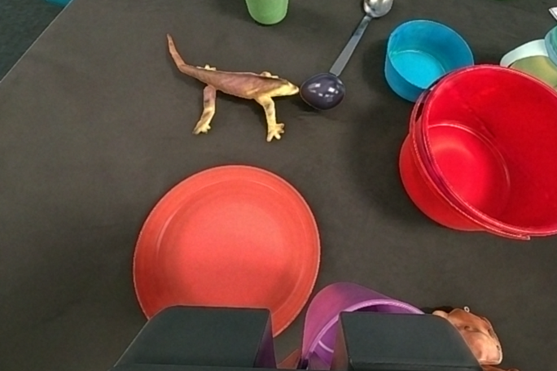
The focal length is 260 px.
1. What would it take, sideways and vertically, for the arm to point at the big red pot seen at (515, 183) in metres?
Correction is 0.258 m to the right and 0.026 m up.
2. Along the gripper's axis, how far is the big red pot ahead of the jaws in metres?
0.213 m forward.
